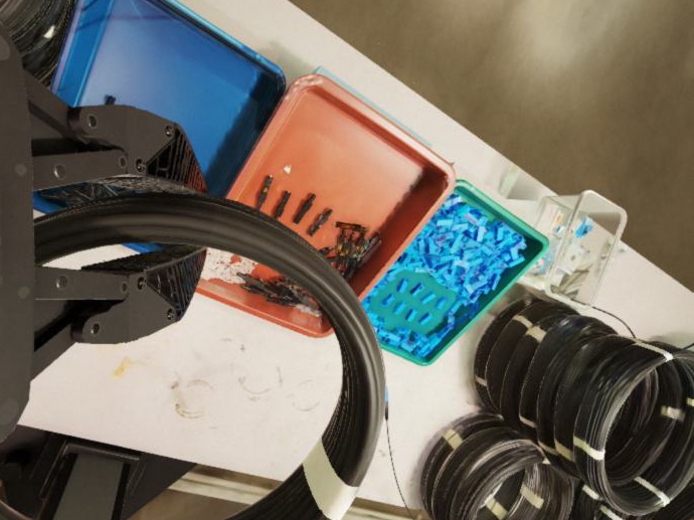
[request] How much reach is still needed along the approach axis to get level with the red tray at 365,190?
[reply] 14.7 inches
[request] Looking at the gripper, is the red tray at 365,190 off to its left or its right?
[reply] Right
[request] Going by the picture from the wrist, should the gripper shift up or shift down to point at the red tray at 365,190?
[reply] Up
